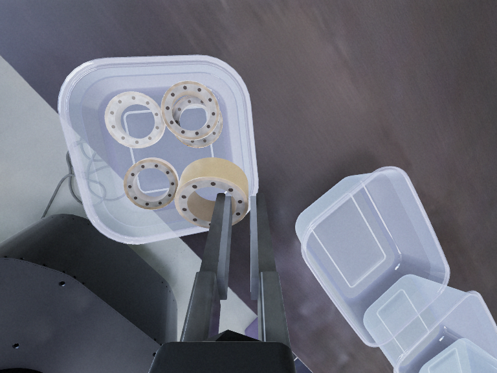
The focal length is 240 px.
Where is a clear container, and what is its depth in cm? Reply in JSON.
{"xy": [354, 230], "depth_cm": 27.7}
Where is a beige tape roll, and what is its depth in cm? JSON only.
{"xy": [208, 99], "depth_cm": 17.5}
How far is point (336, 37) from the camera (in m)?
0.230
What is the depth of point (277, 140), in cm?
23.5
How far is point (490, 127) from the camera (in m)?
0.307
